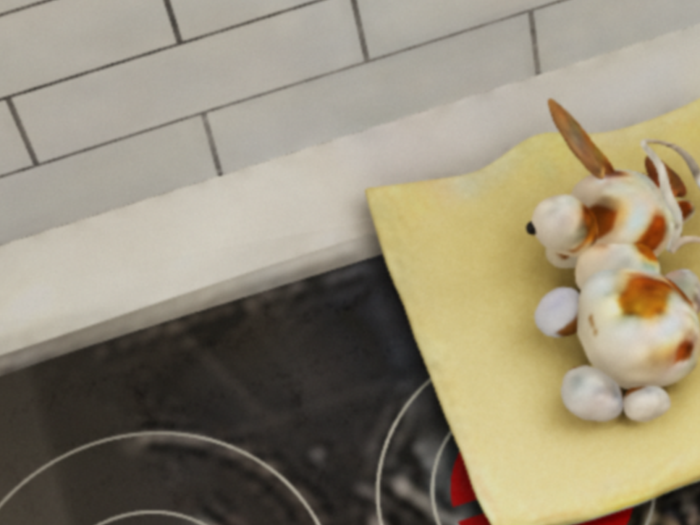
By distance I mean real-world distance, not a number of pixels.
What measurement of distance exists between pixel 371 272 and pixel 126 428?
8.3 centimetres

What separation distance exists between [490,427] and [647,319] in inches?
2.23

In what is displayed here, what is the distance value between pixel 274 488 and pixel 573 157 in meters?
0.129

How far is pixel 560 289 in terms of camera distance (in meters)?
0.756

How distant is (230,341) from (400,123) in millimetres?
86

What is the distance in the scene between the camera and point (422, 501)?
0.765 m

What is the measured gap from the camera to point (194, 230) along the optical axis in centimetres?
81.9

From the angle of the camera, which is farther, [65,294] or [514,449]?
[65,294]

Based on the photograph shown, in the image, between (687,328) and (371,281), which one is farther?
(371,281)

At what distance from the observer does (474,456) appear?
2.498ft

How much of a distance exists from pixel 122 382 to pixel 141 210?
0.058 metres

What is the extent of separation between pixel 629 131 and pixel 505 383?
0.087 meters

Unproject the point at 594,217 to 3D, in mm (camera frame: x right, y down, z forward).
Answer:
(65, -12, 750)

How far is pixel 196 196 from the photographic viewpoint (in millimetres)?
824

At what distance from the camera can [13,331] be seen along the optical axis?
810 millimetres

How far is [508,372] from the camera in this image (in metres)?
0.772

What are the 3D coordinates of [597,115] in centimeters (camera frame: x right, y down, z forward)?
(7.2, -4.3, 82.1)

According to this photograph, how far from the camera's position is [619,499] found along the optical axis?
2.462 ft

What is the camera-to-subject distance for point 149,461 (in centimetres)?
78.1

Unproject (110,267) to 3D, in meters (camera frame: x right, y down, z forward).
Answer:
(-0.070, 0.001, 0.817)
